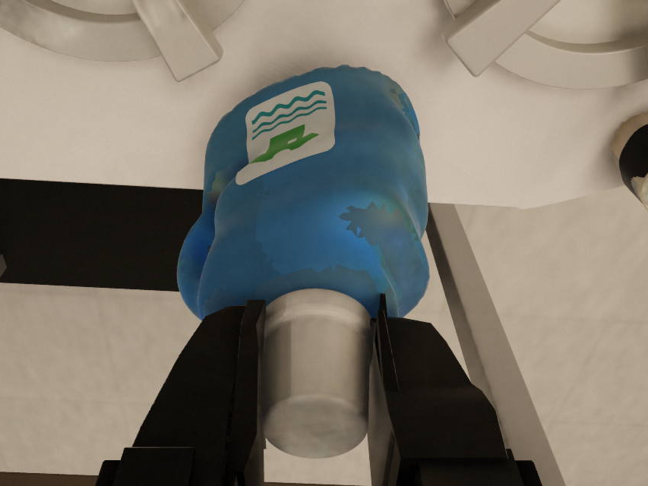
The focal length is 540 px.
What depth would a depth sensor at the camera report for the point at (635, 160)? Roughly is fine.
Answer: That's 21 cm.
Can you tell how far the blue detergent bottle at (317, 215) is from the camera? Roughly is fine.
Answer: It's roughly 11 cm from the lens.
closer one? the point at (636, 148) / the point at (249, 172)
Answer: The nearer one is the point at (249, 172).
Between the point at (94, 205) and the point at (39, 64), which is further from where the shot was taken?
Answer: The point at (94, 205), it's more distant.
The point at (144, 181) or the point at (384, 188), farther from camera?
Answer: It's the point at (144, 181).
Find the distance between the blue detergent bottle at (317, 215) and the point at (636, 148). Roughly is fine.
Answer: Around 16 cm.
